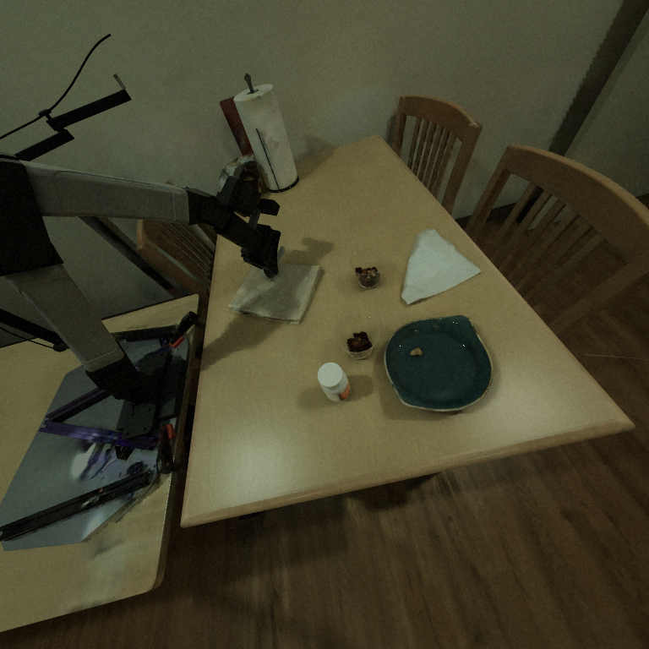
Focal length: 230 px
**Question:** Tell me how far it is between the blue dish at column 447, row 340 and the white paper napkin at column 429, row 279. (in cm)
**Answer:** About 17.1 cm.

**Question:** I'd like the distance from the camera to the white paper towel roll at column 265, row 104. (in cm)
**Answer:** About 74.5 cm.

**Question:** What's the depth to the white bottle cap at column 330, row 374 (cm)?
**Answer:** About 40.2 cm.

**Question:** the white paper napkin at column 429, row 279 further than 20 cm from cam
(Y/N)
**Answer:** Y.

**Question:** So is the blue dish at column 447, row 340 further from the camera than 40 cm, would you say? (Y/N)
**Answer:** Y.

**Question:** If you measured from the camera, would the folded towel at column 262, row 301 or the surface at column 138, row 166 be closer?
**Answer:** The folded towel at column 262, row 301.

